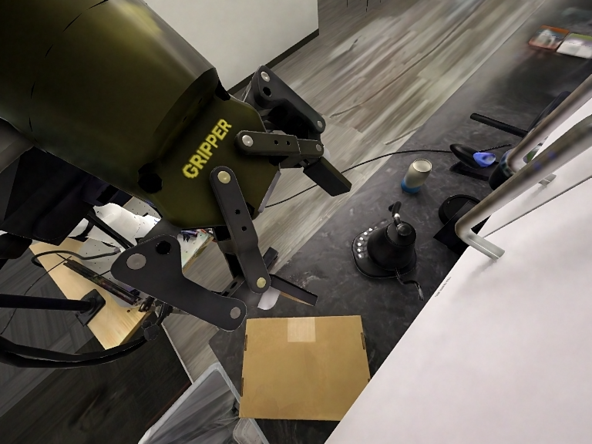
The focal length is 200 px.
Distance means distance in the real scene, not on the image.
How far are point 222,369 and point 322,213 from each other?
1.297m

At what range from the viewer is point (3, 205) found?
0.101 meters

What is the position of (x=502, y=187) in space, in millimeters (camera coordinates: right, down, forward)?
(112, -18, 108)

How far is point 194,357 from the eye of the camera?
1404 mm

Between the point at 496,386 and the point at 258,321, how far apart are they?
0.571 meters

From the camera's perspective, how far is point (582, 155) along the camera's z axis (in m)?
0.145

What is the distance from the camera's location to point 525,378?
6.6cm

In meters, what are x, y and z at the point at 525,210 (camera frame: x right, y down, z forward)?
(0.183, -0.009, 0.160)

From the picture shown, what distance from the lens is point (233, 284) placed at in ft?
0.371

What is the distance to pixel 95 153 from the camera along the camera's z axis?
2.84 inches

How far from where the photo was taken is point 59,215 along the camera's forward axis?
12.2cm

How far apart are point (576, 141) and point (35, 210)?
10.03 inches

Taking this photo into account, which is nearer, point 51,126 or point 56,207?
point 51,126

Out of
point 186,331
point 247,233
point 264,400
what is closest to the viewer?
point 247,233

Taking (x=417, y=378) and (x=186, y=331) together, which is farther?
(x=186, y=331)

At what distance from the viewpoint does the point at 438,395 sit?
9.4 centimetres

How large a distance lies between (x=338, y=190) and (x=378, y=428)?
157 mm
